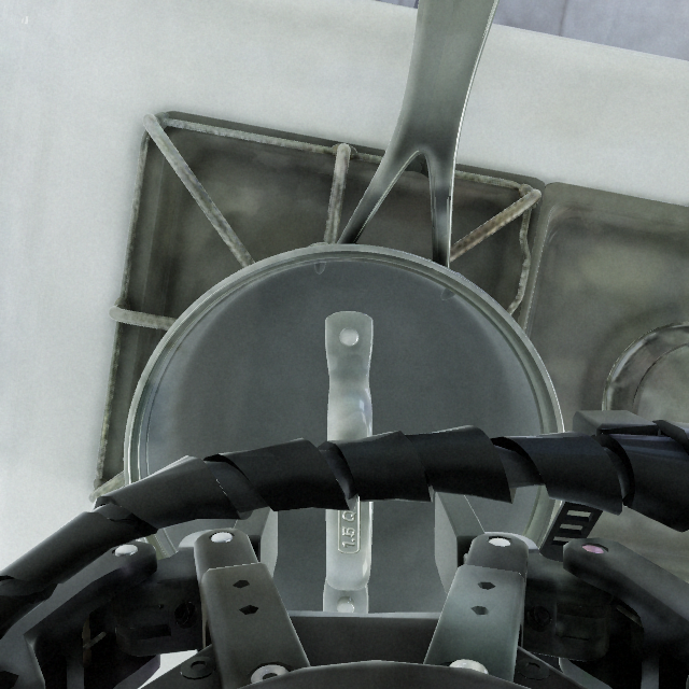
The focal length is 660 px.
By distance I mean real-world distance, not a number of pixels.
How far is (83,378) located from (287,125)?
0.597 feet

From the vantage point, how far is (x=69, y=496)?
1.247ft

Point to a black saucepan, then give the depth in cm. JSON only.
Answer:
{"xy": [448, 68], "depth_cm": 22.3}

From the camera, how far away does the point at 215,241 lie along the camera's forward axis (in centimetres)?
38.4

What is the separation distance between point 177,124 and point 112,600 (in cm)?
28.1

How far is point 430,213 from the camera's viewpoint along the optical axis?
0.385 metres

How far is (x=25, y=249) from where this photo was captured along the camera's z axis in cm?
36.0

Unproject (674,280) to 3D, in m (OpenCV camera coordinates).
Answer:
(0.196, -0.038, 0.391)

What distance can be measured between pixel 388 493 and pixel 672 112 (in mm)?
334

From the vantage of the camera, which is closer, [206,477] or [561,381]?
[206,477]

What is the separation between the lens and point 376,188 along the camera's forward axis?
24.1 centimetres

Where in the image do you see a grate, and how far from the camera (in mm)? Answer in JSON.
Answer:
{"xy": [332, 226], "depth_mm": 332}

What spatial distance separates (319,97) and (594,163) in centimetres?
15.6

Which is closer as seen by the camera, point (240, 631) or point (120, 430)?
point (240, 631)

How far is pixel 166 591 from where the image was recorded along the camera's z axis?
0.133 metres

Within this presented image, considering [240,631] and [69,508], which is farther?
[69,508]

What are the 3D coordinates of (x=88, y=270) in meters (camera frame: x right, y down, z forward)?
(-0.142, -0.041, 0.366)

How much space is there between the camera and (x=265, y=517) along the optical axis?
161 mm

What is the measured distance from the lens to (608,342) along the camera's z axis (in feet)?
1.289
